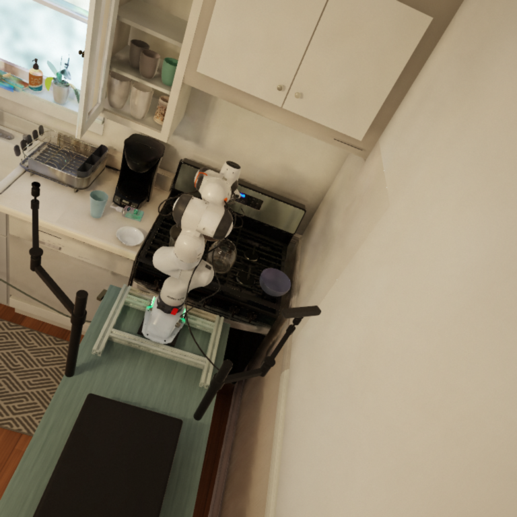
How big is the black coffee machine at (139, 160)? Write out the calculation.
True size ~ 39.0 cm
Edge pixels: (127, 205), (147, 136)
Apparent size = sqrt((147 - 127)**2 + (205 - 136)**2) = 72 px
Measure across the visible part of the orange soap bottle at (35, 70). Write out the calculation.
True size ~ 17.3 cm
Edge pixels: (35, 92), (36, 58)
Apparent size = sqrt((36 - 35)**2 + (92 - 58)**2) = 34 px
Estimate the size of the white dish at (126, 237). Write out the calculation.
True size ~ 13.5 cm
Edge pixels: (116, 235), (143, 235)
Apparent size = 143 - 116 = 27 px
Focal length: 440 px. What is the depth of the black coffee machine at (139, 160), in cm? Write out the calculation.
Depth = focal length * true size / apparent size = 440 * 39.0 / 72 = 238.3 cm
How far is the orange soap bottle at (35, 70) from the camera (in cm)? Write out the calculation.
Depth = focal length * true size / apparent size = 440 * 17.3 / 34 = 223.9 cm
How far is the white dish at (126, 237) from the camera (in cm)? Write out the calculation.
Depth = focal length * true size / apparent size = 440 * 13.5 / 27 = 220.0 cm
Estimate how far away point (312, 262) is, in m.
2.324
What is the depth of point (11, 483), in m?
1.407
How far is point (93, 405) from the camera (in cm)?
156.0
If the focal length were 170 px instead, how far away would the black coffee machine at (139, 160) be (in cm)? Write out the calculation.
Depth = focal length * true size / apparent size = 170 * 39.0 / 72 = 92.1 cm
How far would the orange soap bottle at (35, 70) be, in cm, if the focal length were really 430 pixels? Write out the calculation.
Depth = focal length * true size / apparent size = 430 * 17.3 / 34 = 218.8 cm
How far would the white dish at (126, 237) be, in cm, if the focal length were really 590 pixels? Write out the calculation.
Depth = focal length * true size / apparent size = 590 * 13.5 / 27 = 295.0 cm
